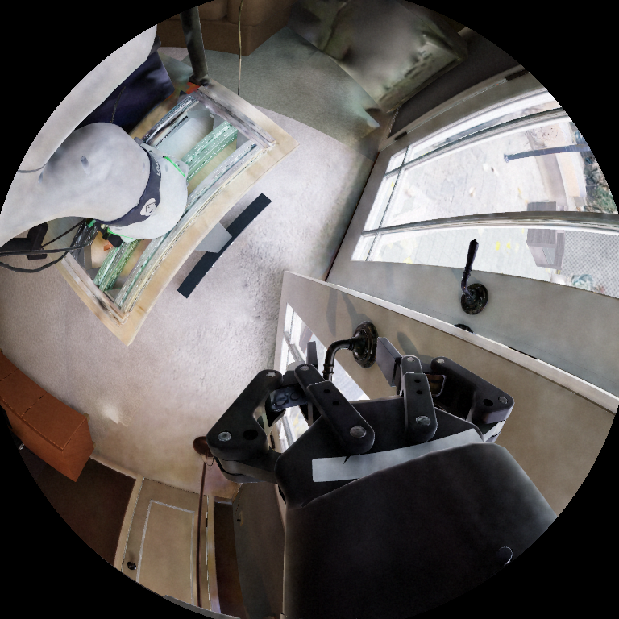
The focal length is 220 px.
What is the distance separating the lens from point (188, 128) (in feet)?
1.07

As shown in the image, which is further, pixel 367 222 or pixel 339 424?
pixel 367 222

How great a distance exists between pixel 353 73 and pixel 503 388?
186.2 centimetres

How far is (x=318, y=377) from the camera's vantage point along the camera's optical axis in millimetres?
110

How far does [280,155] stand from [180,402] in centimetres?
139.3

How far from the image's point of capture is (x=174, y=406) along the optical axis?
1.14m

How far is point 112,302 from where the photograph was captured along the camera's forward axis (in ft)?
1.11

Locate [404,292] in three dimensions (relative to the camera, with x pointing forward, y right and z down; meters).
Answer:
(0.592, 0.268, -0.047)

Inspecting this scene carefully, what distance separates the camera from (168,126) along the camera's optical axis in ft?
0.93

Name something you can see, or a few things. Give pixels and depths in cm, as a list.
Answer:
- floor lamp (197, 444): 120.6 cm

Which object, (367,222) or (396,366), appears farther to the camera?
(367,222)

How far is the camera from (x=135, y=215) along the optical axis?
0.22m

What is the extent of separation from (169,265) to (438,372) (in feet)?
1.57

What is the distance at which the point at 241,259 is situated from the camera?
3.539ft

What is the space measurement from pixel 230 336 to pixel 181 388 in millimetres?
470

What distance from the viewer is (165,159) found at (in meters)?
0.23

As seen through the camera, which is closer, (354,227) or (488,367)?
(488,367)

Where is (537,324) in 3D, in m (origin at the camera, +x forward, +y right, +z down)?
(0.226, 0.373, 0.024)
